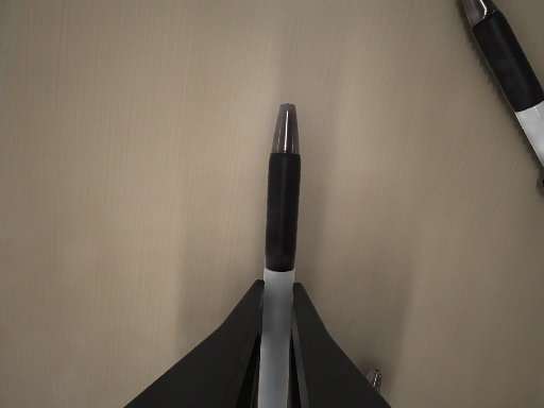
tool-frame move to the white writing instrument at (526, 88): Right: 9.1 centimetres, up: 6.5 centimetres, forward: 4.8 centimetres
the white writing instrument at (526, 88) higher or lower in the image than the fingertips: Higher
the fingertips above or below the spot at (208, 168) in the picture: Below
